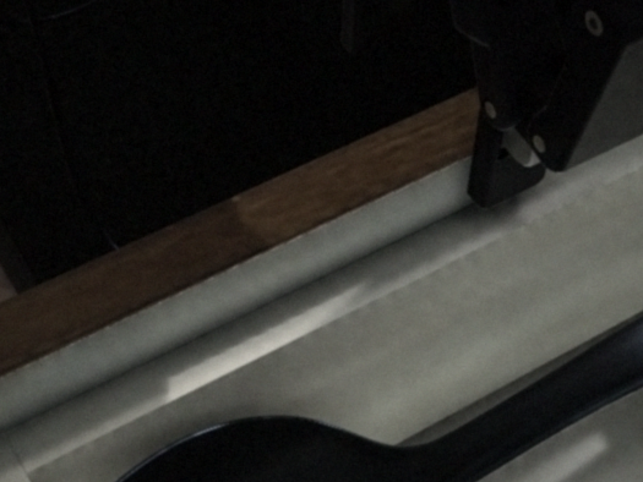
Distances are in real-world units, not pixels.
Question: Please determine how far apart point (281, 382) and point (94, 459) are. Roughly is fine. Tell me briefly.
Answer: Approximately 5 cm.

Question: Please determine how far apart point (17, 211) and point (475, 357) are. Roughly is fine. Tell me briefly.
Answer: Approximately 101 cm.

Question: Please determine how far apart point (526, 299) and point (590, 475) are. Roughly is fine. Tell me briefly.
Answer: Approximately 6 cm.

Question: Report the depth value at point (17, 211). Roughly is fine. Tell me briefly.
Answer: Depth: 140 cm.

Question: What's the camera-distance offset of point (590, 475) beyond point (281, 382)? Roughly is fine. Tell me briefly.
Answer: Around 6 cm deeper.

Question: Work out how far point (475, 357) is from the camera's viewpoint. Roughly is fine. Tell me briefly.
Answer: 45 cm.

